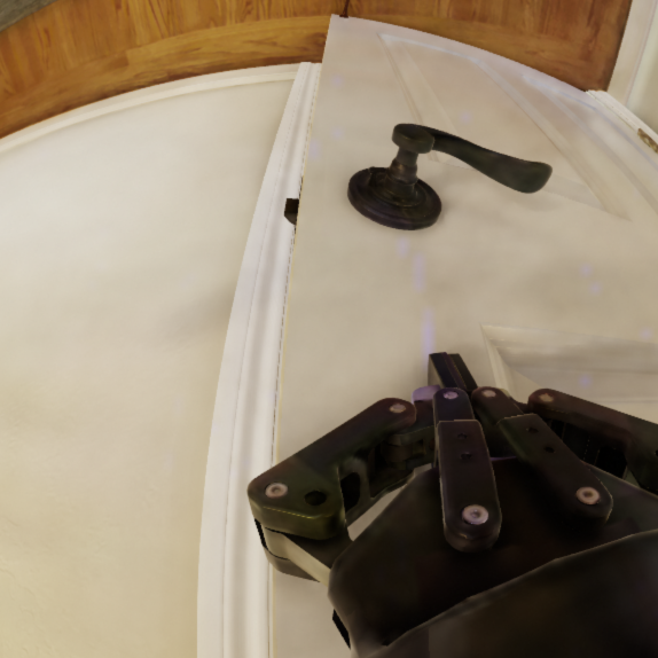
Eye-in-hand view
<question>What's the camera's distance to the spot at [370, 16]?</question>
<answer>About 79.0 centimetres</answer>
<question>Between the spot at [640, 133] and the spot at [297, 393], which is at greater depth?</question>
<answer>The spot at [640, 133]</answer>
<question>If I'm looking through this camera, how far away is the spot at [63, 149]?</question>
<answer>About 76.2 centimetres</answer>
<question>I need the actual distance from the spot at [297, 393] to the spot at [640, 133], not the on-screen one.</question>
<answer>About 109.8 centimetres</answer>
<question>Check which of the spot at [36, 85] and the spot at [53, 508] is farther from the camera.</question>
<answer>The spot at [36, 85]</answer>
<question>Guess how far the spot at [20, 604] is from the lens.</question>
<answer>About 21.6 centimetres</answer>
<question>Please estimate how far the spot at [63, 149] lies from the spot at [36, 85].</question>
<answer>About 45.5 centimetres</answer>
